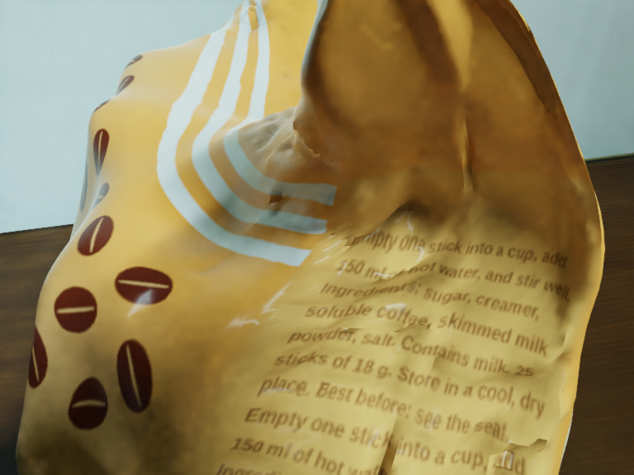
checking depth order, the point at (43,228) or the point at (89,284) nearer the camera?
The point at (89,284)

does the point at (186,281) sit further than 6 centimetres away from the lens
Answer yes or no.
Yes

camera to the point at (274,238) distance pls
Approx. 10.2 centimetres

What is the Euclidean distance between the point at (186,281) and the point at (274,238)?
Approx. 1.8 centimetres

